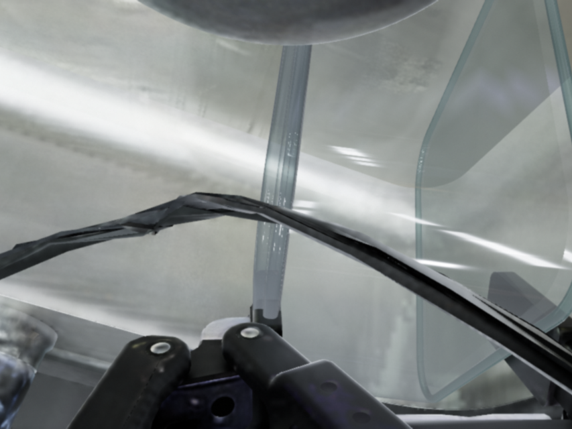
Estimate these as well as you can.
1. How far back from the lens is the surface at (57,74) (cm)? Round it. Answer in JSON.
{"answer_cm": 30}
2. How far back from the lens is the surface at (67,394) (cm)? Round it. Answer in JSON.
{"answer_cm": 38}
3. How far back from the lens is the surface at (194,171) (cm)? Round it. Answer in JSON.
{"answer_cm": 32}
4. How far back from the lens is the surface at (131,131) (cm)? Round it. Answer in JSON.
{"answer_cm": 31}
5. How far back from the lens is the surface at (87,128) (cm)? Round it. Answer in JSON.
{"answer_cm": 31}
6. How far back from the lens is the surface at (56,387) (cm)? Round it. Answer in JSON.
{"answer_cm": 38}
